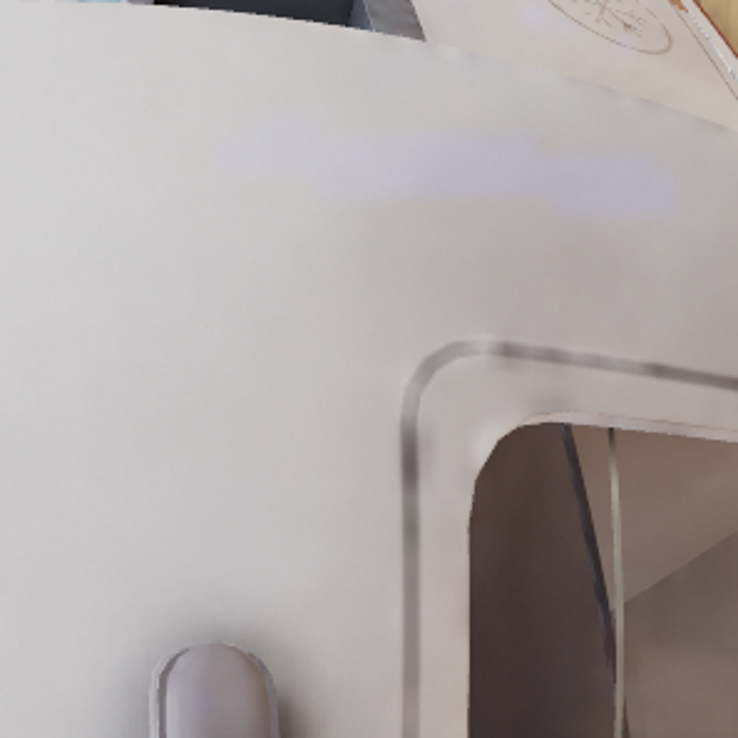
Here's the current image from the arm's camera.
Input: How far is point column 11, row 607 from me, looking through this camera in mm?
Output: About 89 millimetres from the camera.
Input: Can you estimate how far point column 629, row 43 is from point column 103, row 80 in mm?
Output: ~345 millimetres
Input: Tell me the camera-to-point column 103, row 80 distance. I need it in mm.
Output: About 116 millimetres.
